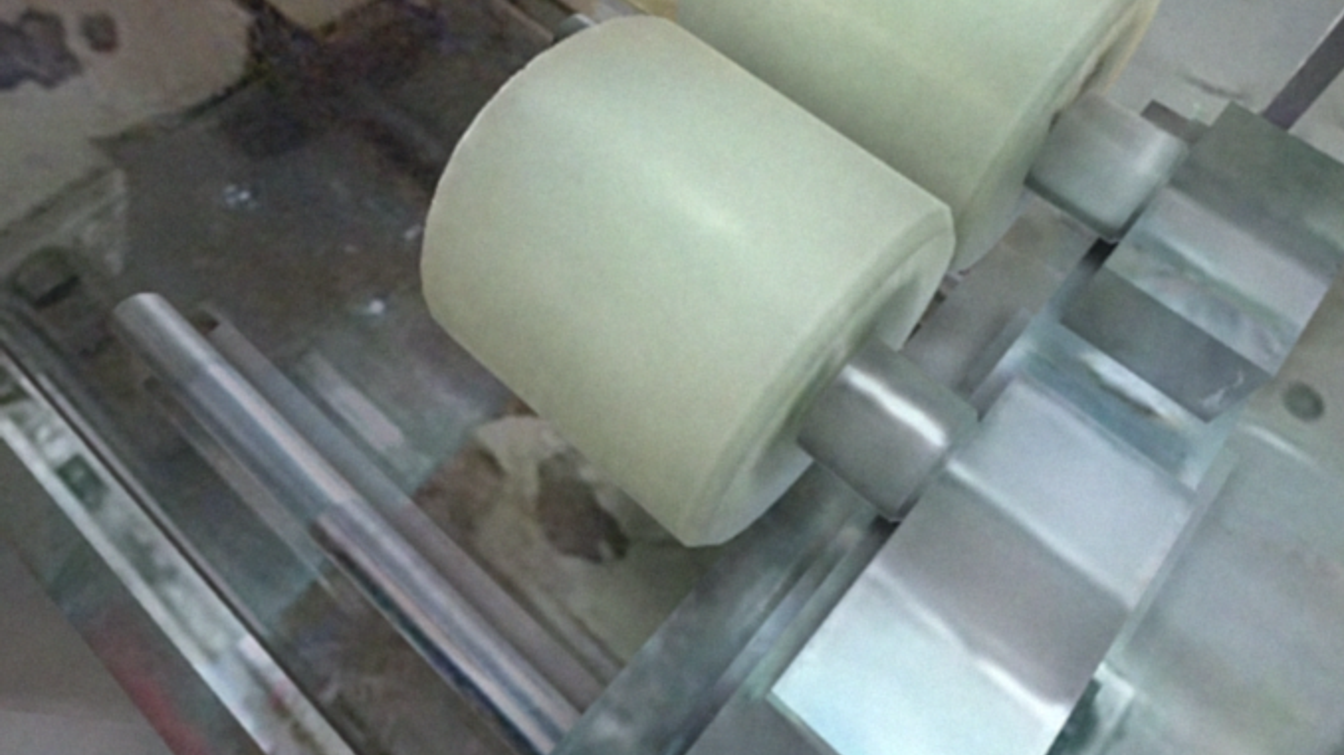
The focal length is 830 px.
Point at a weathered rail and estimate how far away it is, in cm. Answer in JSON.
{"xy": [70, 514], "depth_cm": 33.2}
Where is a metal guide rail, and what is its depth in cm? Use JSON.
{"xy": [522, 674], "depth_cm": 27.9}
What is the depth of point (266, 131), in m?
0.436
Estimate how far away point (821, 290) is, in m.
0.104
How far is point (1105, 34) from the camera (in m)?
0.132
